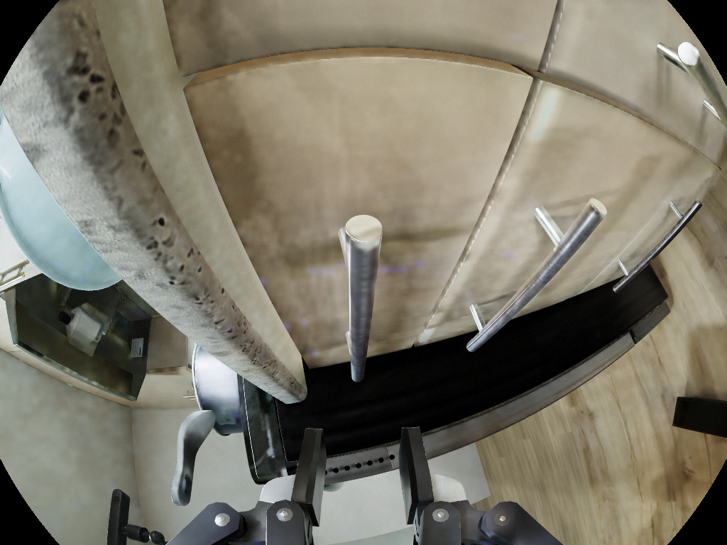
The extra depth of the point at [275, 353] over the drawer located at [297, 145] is 4 in.
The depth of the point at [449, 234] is 6 in.
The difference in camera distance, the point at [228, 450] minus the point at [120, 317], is 19 in.
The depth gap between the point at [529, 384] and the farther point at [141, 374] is 25 in.
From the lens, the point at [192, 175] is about 3 in away.
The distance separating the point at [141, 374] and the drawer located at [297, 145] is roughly 55 in.
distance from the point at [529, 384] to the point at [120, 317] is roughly 61 in
